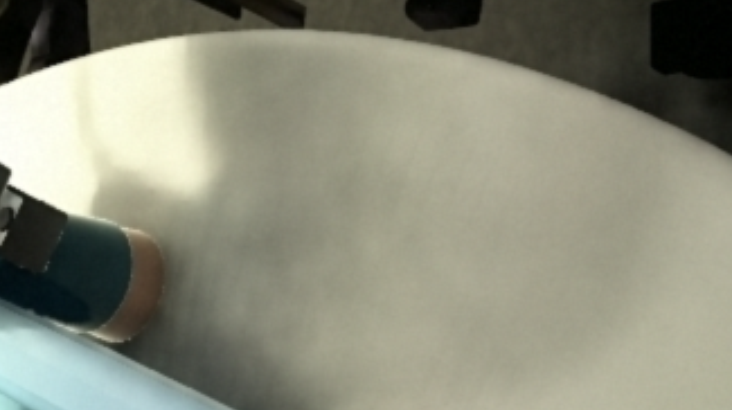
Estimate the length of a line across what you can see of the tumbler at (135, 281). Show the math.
Physical span ≈ 3.9 cm
Edge pixels: (117, 342), (149, 236)
Apparent span = √((149 − 117)² + (342 − 236)²) = 111 px
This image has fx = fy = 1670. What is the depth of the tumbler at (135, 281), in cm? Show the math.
Distance = focal length × physical span ÷ apparent span = 1670 × 3.9 ÷ 111 = 58.7 cm
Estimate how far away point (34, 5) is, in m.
0.794
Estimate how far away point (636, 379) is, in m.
0.451
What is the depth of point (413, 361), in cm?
50.5
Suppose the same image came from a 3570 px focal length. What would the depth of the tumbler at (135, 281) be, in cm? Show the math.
Distance = focal length × physical span ÷ apparent span = 3570 × 3.9 ÷ 111 = 125.4 cm
